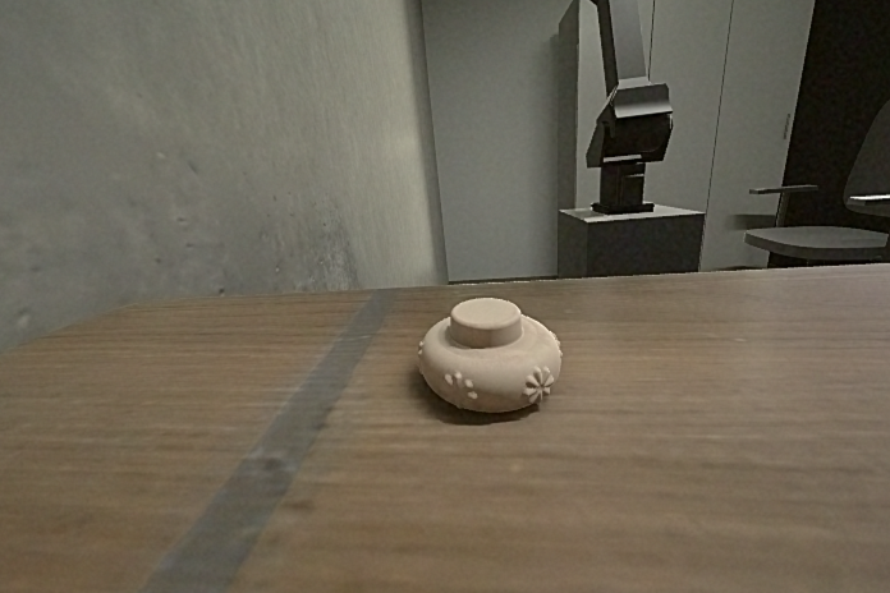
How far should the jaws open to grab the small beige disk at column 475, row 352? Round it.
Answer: 5 cm
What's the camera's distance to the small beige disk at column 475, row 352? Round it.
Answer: 11 cm
